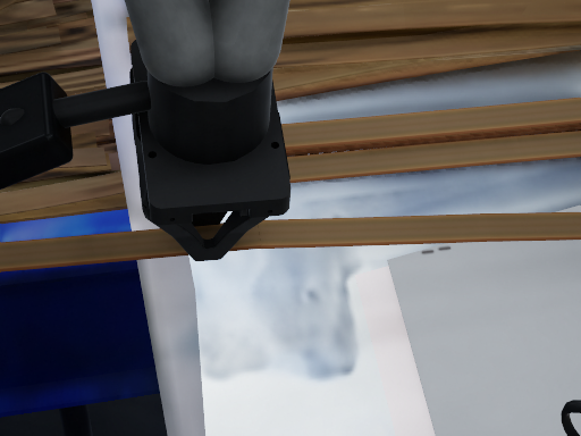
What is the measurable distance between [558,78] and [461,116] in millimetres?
68

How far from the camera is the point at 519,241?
3.809 feet

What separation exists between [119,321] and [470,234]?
0.49 m

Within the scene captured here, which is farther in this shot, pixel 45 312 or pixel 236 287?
pixel 45 312

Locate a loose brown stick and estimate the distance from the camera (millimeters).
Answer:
(50, 198), 1543 millimeters

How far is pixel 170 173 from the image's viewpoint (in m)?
0.99

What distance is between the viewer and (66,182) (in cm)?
154.9

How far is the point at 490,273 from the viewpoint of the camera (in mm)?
1148

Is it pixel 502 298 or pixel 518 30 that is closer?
pixel 502 298

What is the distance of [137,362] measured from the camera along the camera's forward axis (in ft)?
5.26

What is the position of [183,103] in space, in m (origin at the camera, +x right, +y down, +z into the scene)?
(-0.048, -0.051, 0.962)

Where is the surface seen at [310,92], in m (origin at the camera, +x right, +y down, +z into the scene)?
(0.011, -0.070, 1.210)

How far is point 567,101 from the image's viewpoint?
1209mm

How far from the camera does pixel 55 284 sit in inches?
58.91

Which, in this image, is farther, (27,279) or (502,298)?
(27,279)

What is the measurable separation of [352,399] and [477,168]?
0.539 ft

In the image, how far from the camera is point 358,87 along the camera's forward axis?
4.000ft
